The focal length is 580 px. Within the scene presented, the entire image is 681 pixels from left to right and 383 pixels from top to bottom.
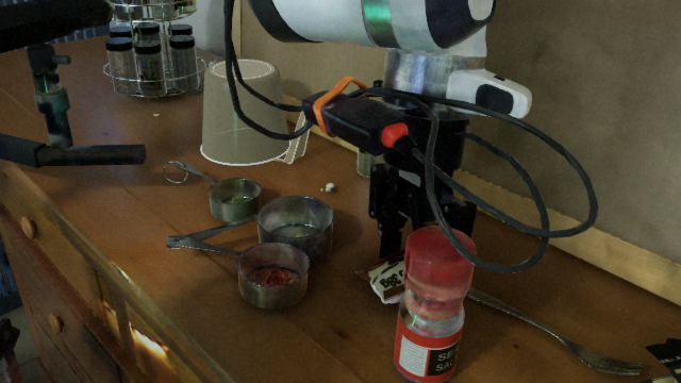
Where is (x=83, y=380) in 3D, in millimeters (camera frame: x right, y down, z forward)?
(-525, 386, 1176)

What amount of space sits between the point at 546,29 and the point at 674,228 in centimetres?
23.7

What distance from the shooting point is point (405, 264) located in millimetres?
443

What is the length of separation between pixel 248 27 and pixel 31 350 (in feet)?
4.16

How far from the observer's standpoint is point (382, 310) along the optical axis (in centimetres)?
56.1

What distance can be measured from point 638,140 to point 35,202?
2.363 ft

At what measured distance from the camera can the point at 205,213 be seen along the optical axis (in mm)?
702

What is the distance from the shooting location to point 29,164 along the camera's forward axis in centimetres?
66.7

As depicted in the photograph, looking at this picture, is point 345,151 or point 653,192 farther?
point 345,151

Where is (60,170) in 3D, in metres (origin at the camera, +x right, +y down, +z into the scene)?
(-0.382, -0.028, 0.784)

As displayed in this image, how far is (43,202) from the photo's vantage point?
727mm

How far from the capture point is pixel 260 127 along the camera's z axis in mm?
538

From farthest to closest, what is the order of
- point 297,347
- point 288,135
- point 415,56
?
point 288,135
point 297,347
point 415,56

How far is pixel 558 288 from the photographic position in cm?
59.8

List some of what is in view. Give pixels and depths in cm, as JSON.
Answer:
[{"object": "metal fork", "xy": [595, 364], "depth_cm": 50.5}, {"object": "small measuring cup", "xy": [234, 188], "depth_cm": 72.8}, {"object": "red container", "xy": [428, 333], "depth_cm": 45.0}, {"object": "spice jar", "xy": [182, 63], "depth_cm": 99.6}, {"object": "large measuring cup", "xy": [319, 217], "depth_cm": 66.7}]

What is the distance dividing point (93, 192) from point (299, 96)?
346 mm

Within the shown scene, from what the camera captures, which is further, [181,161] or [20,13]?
[181,161]

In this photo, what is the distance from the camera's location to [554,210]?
65.0cm
